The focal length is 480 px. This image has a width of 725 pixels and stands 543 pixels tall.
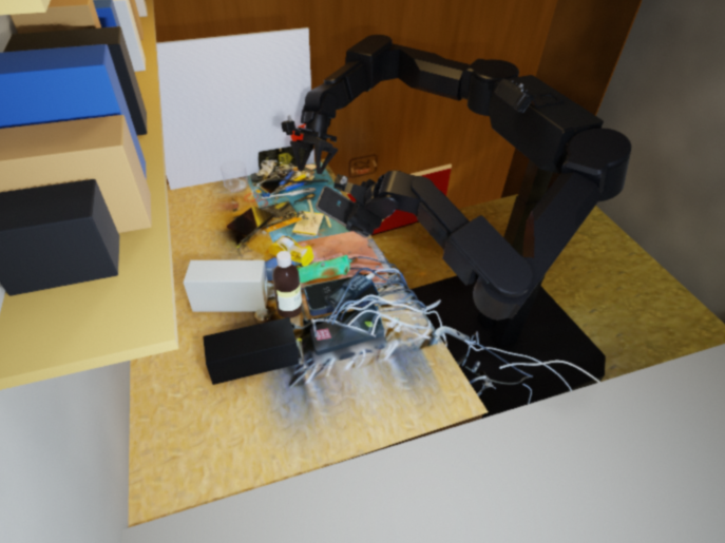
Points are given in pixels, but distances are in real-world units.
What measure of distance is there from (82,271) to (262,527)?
1.549 ft

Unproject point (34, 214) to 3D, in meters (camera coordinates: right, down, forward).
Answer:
(-0.329, -0.057, 0.482)

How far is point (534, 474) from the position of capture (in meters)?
0.811

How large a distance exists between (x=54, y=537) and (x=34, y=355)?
0.695 feet

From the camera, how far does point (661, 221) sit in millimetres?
2392

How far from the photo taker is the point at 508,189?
9.117ft

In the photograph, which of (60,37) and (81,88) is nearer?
(81,88)

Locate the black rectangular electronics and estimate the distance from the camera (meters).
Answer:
(315,309), 1.059 meters

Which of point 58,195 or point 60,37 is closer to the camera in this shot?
point 58,195

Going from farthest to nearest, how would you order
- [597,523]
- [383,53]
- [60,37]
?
1. [383,53]
2. [597,523]
3. [60,37]

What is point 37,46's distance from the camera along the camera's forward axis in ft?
2.120

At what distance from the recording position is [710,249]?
2.174m

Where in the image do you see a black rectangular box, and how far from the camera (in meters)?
(223,359), 0.896 meters

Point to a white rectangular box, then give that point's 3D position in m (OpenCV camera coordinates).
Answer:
(236, 295), at (-0.269, 0.052, 1.034)

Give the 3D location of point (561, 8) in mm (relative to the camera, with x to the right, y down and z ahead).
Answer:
(874, -1152, 2100)

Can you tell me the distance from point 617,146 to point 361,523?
2.811 ft

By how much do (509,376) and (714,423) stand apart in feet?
2.583

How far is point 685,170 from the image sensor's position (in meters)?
2.210

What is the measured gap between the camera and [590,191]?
957 millimetres

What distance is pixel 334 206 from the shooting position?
1.152 m
